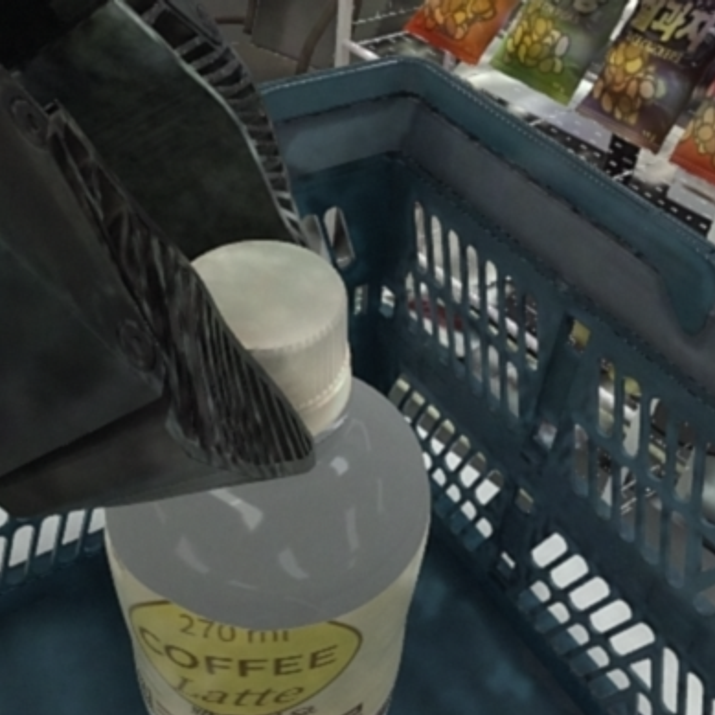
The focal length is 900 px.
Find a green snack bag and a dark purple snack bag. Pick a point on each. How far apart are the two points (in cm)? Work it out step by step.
Green snack bag: at (565, 46), depth ≈ 126.7 cm
Dark purple snack bag: at (633, 85), depth ≈ 119.7 cm
Difference in the image plane ≈ 10.5 cm
Depth difference = 126.7 - 119.7 = 7.0 cm
Distance = sqrt(difference in the image plane^2 + depth difference^2) = sqrt(10.5^2 + 7.0^2) = 12.6 cm
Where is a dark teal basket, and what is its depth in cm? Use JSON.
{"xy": [515, 646], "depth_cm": 45.9}
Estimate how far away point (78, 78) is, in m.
0.142
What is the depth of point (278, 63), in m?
1.967
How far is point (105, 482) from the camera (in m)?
0.103
